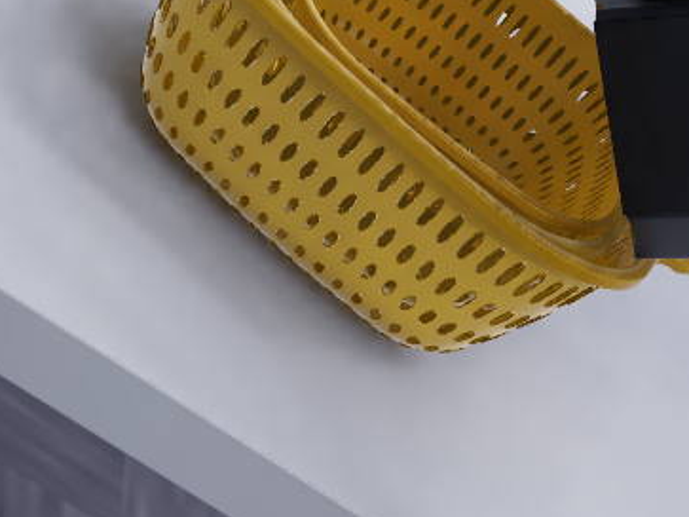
Operator: Estimate how far from the lens the small yellow basket located at (302,4) is. Give it in centimeters. Format: JSON
Robot: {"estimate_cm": 100}
Operator: How far does point (509,56) lie from the point of view of this shot? Give it in centimeters. Format: JSON
Robot: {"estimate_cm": 112}
Operator: How far does the camera sit from point (405,240)? Give it in centimeters. Format: JSON
Robot: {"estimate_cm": 98}
Operator: Measure the straight-line distance from the small yellow basket located at (302,4) to point (302,409). Give it in centimeters. Format: JSON
Robot: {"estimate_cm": 13}
